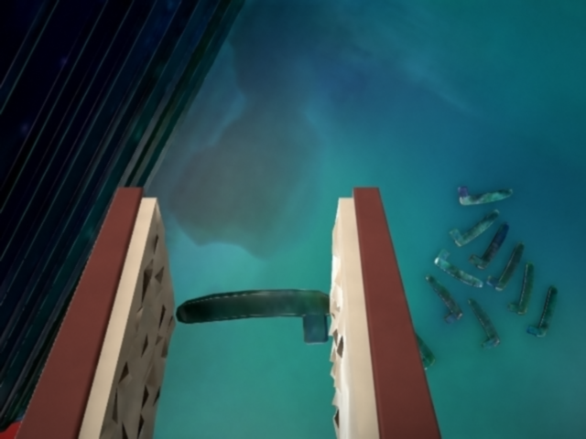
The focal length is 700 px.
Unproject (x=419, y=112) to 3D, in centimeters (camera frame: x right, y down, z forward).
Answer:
(5.6, -4.7, 30.9)

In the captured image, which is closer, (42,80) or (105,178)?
(42,80)

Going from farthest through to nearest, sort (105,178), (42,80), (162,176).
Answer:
(162,176)
(105,178)
(42,80)

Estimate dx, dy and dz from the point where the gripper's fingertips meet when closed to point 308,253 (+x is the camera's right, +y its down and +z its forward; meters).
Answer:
(0.013, 0.010, 0.206)

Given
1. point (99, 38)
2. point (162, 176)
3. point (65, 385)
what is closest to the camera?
point (65, 385)

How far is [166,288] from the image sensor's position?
9.9cm

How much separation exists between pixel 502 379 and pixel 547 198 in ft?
0.273

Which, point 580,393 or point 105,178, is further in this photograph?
point 580,393

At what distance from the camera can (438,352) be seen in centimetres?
30.9

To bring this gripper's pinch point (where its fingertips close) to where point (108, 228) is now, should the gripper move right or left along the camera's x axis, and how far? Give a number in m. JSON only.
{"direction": "left", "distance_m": 0.017}

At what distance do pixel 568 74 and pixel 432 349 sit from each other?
13.7 centimetres

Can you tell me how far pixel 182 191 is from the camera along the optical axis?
307 mm

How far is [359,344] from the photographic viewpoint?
0.246 feet

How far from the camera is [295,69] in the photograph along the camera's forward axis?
30.8 centimetres

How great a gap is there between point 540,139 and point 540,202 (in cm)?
2.8

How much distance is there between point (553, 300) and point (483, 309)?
31 mm

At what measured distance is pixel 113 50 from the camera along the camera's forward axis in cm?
20.8

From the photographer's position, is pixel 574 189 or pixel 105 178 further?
pixel 574 189

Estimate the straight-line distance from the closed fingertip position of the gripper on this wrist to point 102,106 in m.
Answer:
0.129

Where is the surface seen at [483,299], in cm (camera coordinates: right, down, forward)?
(8.5, 3.6, 31.0)

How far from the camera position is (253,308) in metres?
0.107

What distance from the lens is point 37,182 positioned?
194 millimetres

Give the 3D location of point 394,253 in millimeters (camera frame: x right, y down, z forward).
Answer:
(12, 4, 85)

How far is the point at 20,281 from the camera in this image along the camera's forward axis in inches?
8.89

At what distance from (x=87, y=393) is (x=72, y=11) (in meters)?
0.125

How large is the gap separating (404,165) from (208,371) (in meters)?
0.126

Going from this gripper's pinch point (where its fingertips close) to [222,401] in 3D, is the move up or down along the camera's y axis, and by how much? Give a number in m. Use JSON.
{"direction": "down", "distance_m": 0.075}
